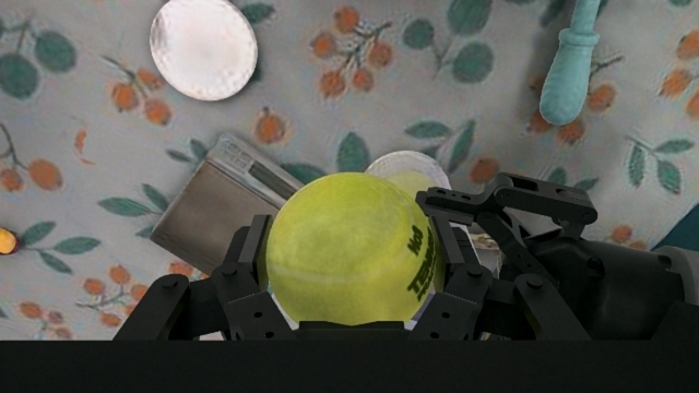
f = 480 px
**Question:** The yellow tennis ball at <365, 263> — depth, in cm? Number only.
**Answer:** 15.9

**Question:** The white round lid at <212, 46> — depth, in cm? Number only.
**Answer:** 34.8

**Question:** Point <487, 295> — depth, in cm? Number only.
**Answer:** 15.7

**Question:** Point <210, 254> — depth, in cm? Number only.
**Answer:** 42.6

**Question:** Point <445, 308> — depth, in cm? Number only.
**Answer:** 13.7

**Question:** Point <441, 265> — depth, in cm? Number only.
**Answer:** 17.5

